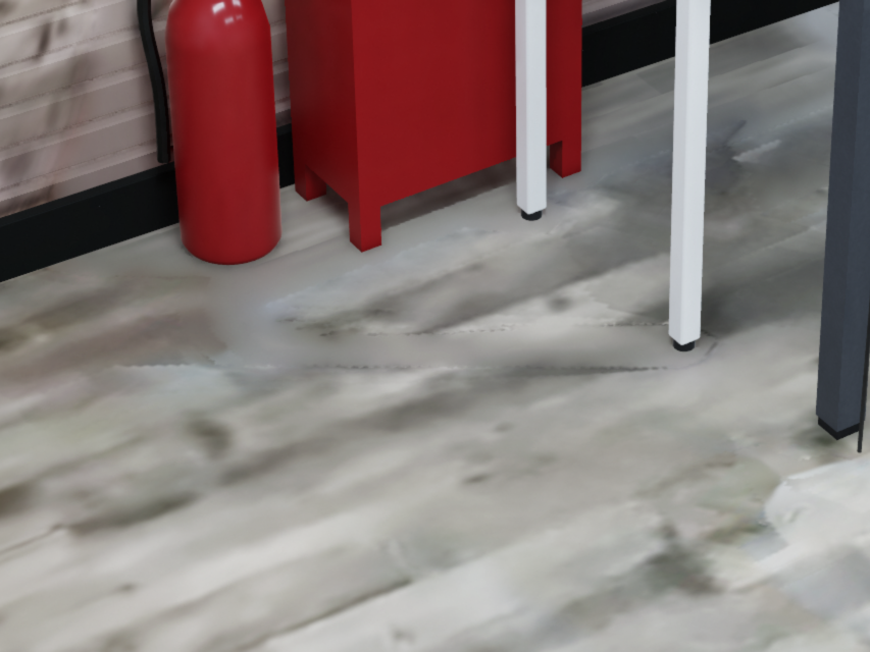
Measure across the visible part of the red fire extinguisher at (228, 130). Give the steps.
Physical size: about 13.1 cm
Opposite edges: (172, 134), (276, 128)
Size in the image = sqrt((276 - 172)^2 + (134 - 128)^2) = 104 px
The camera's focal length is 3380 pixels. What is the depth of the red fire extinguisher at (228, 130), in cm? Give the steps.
Depth = focal length * physical size / size in the image = 3380 * 13.1 / 104 = 425.8 cm
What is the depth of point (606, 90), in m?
4.65
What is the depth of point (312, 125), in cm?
434.8
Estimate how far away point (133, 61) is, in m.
4.26
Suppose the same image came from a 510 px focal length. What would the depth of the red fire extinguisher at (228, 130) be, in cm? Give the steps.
Depth = focal length * physical size / size in the image = 510 * 13.1 / 104 = 64.2 cm
